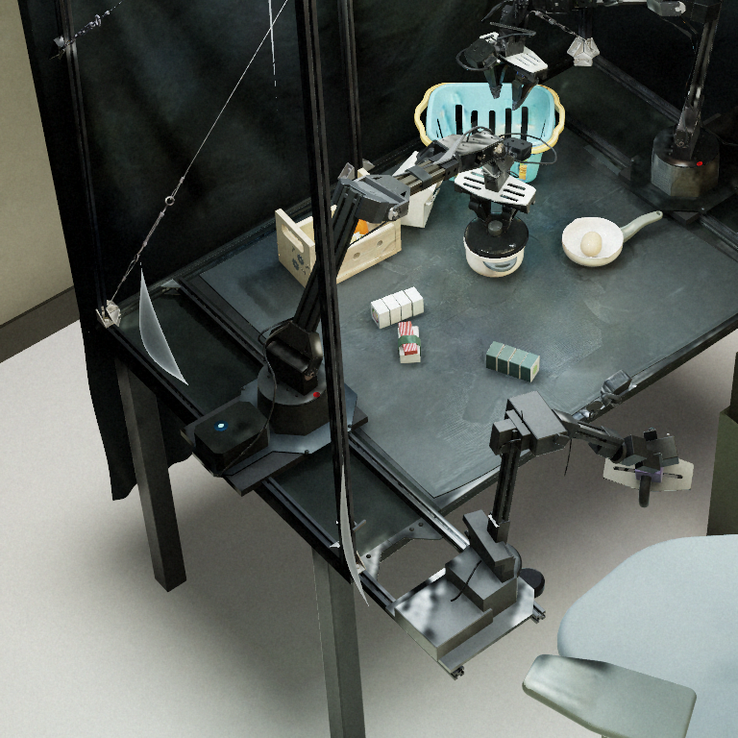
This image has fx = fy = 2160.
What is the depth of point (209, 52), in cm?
377.2
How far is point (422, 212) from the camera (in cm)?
407.6
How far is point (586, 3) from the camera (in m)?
3.896
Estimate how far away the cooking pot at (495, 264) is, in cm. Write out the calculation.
Physical size: about 10.2 cm
Edge pixels: (466, 257), (520, 263)
Size in pixels = sqrt((520 - 466)^2 + (263 - 257)^2) = 54 px
Distance from the camera = focal length * physical size / size in pixels = 2160 * 10.2 / 54 = 408.0 cm
